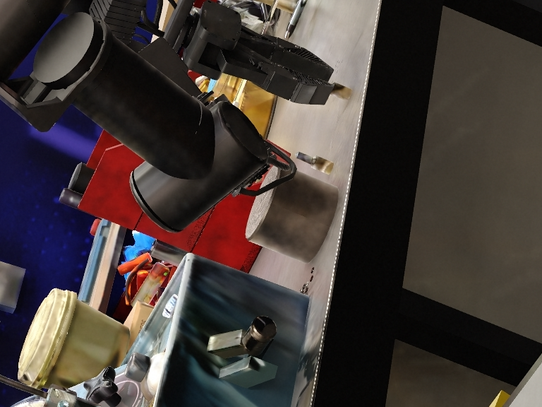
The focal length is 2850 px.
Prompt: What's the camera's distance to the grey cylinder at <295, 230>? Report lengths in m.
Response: approximately 3.08 m

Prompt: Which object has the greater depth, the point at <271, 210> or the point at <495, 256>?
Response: the point at <495, 256>

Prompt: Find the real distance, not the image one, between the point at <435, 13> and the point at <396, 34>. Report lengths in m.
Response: approximately 0.08 m

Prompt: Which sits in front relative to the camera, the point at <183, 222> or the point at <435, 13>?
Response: the point at <183, 222>

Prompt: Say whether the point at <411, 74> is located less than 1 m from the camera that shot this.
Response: nope

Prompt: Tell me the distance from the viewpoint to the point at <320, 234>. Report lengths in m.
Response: approximately 3.09 m

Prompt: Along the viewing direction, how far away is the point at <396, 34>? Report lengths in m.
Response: approximately 3.29 m

